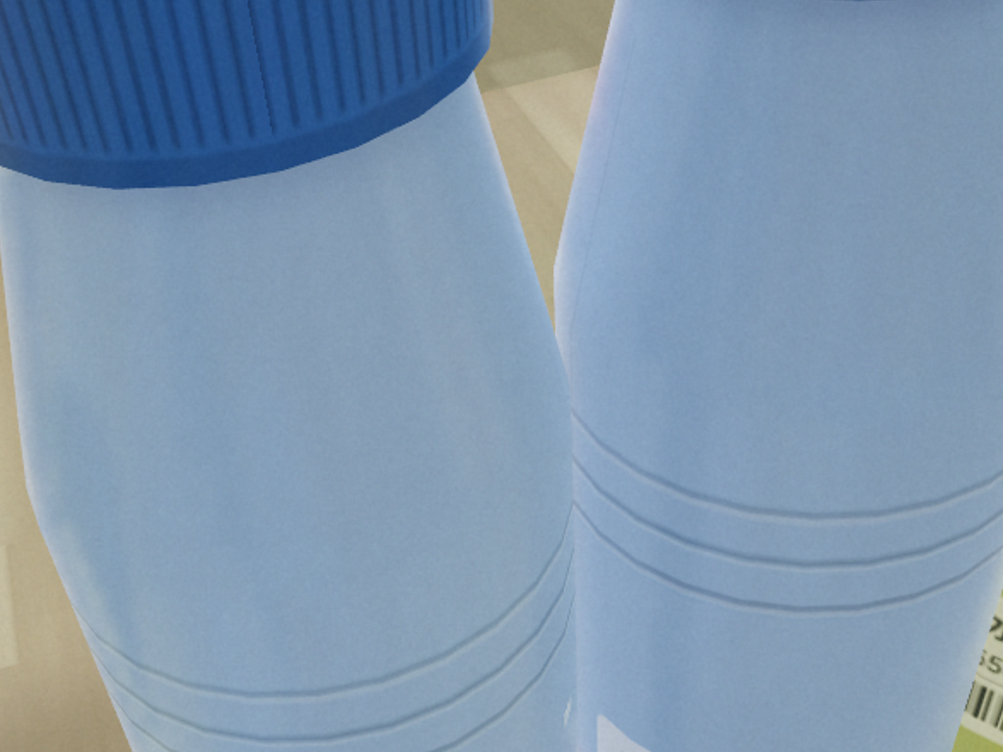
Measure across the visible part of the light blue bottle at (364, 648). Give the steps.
Actual size ≈ 5.8 cm
Endpoints: (110, 697), (575, 609)
Size in pixels = √((575 − 110)² + (697 − 609)²) = 473 px
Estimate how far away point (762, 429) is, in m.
0.149
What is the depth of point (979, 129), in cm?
12.9
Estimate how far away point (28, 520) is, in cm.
129.7
